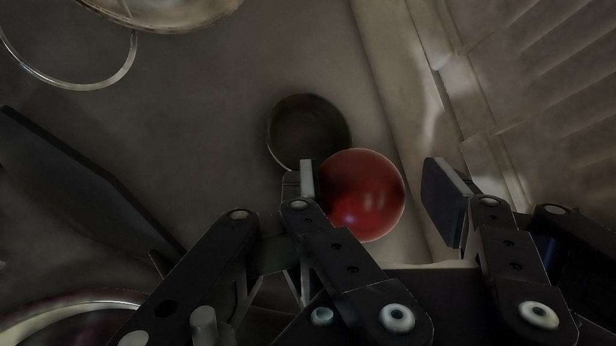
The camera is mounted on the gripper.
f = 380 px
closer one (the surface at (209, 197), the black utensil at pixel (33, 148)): The black utensil at pixel (33, 148)
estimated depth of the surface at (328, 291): 8.3cm
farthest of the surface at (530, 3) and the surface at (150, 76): The surface at (150, 76)
